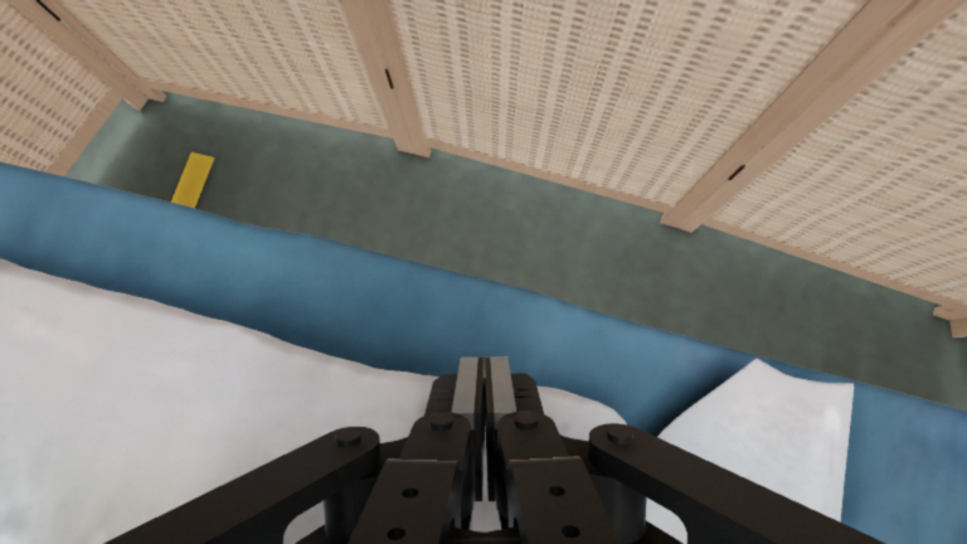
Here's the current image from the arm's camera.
From the hand's current position, pixel 525,357 is to the right.
The side of the gripper that pixel 802,370 is on is the right.
The off-center distance of pixel 787,448 from the gripper centerline is 0.097 meters right.
